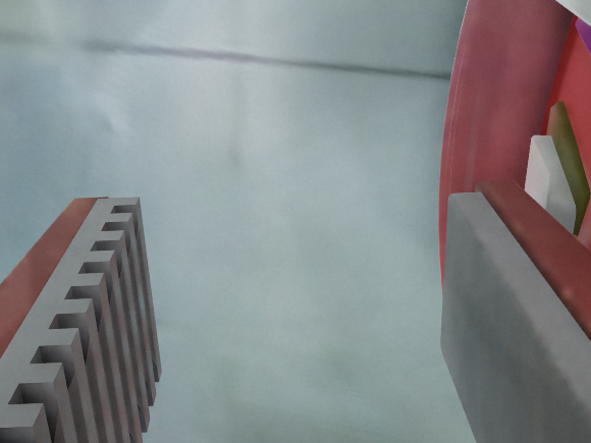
In the real scene, the point at (x=541, y=166) and the point at (x=575, y=89) are separated by 0.9 cm, point to point.
The distance between the lens and the point at (x=446, y=150) is 9.3 cm.
From the viewpoint of this photo, the point at (x=575, y=89) is 7.7 cm away.
Given the point at (x=480, y=251) and the point at (x=553, y=101), the farther one from the lens is the point at (x=553, y=101).
The point at (x=541, y=166) appears at a camera distance of 7.7 cm.
The point at (x=530, y=22) is at a depth of 8.5 cm.
The point at (x=466, y=85) is at a depth of 8.9 cm.
Taking depth into account, the point at (x=446, y=150) and the point at (x=480, y=251) are 3.5 cm apart.
